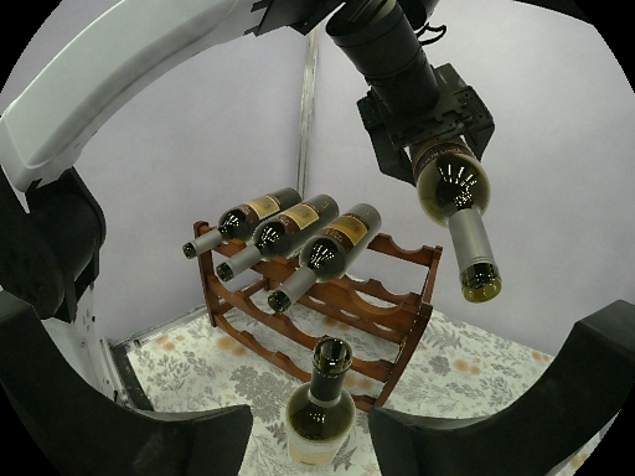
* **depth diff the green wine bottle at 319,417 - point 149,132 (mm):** -219
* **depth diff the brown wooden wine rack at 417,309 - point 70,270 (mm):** 167
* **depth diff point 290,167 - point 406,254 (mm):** 337
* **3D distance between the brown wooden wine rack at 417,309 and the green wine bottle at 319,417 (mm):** 163
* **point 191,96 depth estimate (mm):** 441
